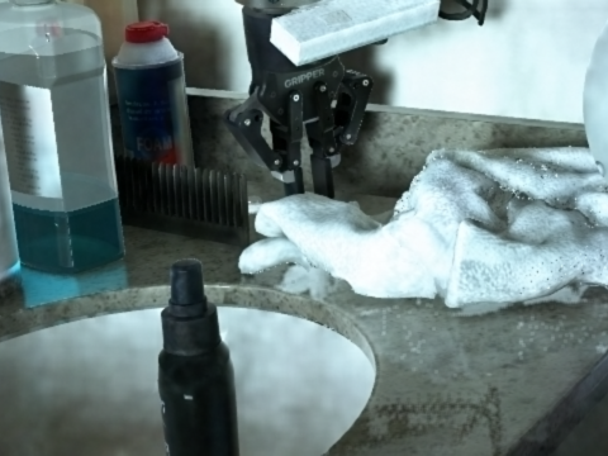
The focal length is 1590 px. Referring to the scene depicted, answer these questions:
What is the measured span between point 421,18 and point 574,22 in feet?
0.435

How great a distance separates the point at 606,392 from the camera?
105.8 cm

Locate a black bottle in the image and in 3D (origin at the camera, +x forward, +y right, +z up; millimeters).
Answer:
[203, 408], at (743, -47, -85)

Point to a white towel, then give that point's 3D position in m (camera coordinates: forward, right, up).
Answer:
(503,240), at (1.119, 0.141, -0.008)

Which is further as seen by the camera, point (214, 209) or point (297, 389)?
point (214, 209)

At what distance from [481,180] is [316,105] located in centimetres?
19.2

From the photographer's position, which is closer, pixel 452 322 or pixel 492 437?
pixel 492 437

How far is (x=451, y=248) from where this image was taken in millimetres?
1134

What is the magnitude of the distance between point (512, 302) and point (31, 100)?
1.303ft

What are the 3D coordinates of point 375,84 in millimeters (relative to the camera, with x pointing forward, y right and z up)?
(1384, 62, 125)

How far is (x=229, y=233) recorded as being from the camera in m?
1.293

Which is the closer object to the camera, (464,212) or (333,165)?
(464,212)

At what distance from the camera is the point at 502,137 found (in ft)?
4.297

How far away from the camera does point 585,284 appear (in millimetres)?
1146

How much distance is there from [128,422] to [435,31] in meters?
0.415

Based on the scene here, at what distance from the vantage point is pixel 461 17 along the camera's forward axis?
4.135ft

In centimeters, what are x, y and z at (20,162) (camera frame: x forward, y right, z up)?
(124.3, -22.2, 5.1)

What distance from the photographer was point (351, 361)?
113.8 centimetres

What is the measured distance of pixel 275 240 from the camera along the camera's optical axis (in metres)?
1.210
